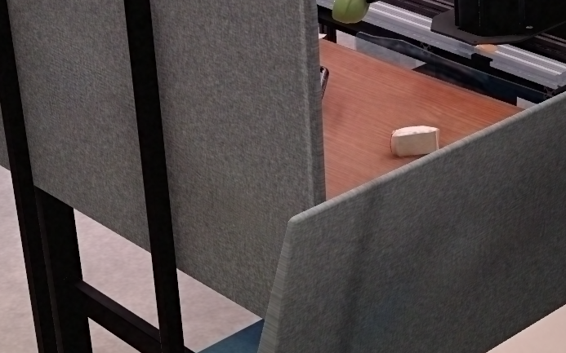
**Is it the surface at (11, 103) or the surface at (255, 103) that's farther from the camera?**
the surface at (11, 103)

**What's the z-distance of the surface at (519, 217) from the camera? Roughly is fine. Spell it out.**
one hundred forty-six centimetres

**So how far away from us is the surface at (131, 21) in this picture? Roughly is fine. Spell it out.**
one hundred forty-eight centimetres

